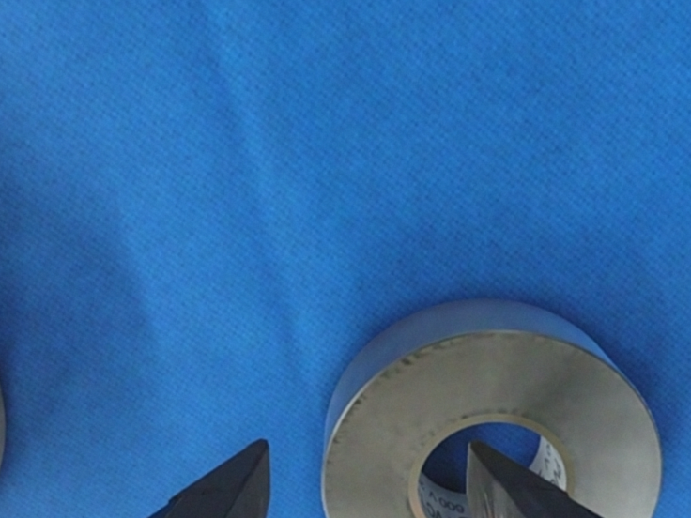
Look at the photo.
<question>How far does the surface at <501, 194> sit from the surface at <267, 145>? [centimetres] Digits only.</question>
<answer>5.3</answer>
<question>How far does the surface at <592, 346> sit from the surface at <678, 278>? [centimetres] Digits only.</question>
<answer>2.9</answer>
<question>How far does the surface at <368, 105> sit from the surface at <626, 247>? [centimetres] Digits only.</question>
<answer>6.7</answer>
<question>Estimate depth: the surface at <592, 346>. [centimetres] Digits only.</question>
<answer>13.4</answer>
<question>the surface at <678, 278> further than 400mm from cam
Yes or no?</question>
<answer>no</answer>
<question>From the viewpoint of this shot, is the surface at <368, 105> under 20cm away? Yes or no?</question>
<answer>yes</answer>
